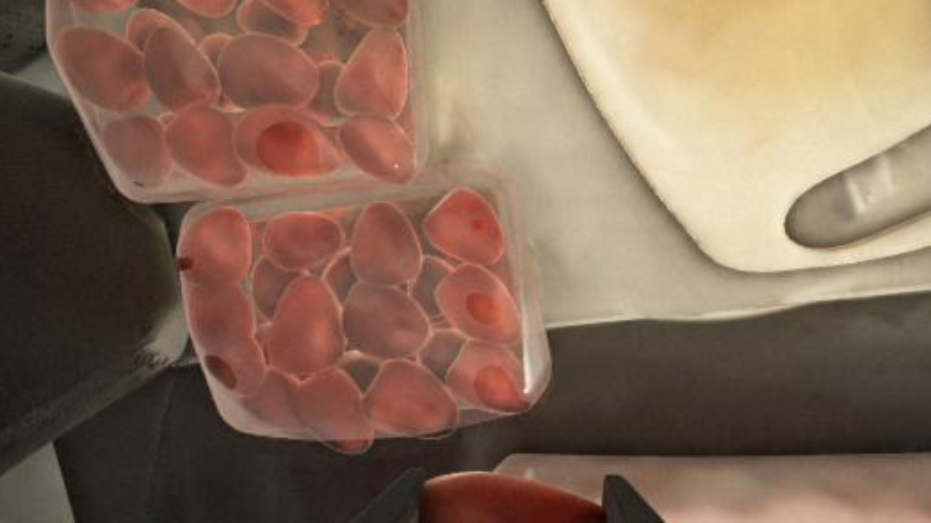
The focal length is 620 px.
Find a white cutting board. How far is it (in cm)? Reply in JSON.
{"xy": [855, 29], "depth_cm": 25.9}
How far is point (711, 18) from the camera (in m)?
0.263
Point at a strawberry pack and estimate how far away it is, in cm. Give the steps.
Position in the image: (308, 95)
Edges: (57, 70), (421, 37)
Size in pixels = √((421 − 57)² + (70 − 37)²) = 365 px
Real size ≈ 14.2 cm
Depth = focal length × real size / size in pixels = 620 × 14.2 / 365 = 24.1 cm
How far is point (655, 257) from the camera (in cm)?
29.3
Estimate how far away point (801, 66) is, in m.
0.263
